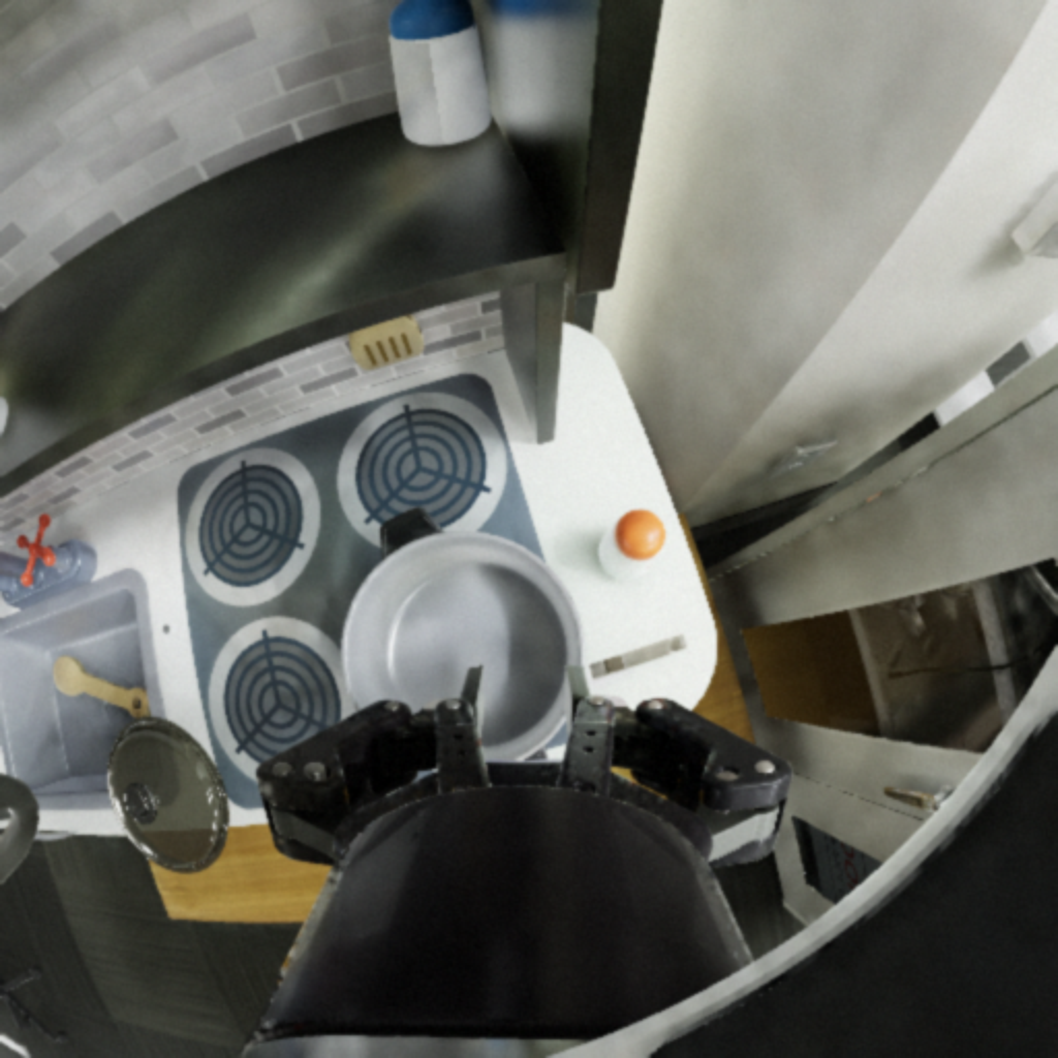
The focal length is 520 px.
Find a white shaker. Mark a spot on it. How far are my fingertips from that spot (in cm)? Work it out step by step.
Where the fingertips would meet: at (525, 689), depth ≈ 20.5 cm
White shaker: at (633, 546), depth ≈ 26.4 cm
Ahead = object depth - fingertip depth = 26.4 - 20.5 = 5.9 cm
Right of the fingertips ≈ 5.6 cm
Down from the fingertips ≈ -5.7 cm
Straight-line distance = sqrt(ahead^2 + right^2 + down^2) = sqrt(5.9^2 + 5.6^2 + (-5.7)^2) = 9.9 cm
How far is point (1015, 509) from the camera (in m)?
0.29
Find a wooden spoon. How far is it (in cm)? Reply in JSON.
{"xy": [102, 689], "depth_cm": 34.9}
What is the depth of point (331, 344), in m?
0.30
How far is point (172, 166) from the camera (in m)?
0.14
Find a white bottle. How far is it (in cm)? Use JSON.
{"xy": [449, 63], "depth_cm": 11.7}
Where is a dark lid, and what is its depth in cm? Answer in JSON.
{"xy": [176, 833], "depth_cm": 24.8}
